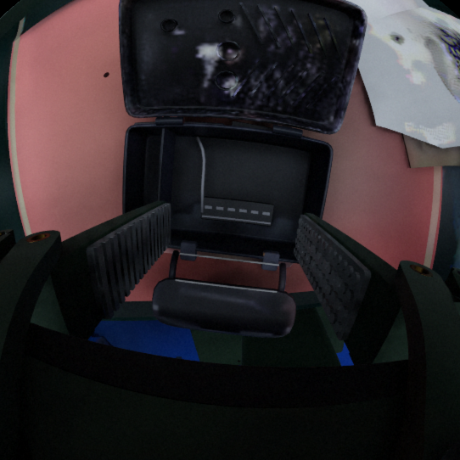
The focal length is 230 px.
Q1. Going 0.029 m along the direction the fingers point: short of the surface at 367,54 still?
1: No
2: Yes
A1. 2

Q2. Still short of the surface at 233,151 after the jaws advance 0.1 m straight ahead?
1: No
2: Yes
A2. 1

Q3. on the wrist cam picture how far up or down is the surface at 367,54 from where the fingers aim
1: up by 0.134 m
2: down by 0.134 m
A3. 1

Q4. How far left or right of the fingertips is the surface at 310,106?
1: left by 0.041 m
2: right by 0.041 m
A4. 2

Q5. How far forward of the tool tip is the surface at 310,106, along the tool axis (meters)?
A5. 0.011 m

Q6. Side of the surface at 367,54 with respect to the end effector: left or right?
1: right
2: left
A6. 1

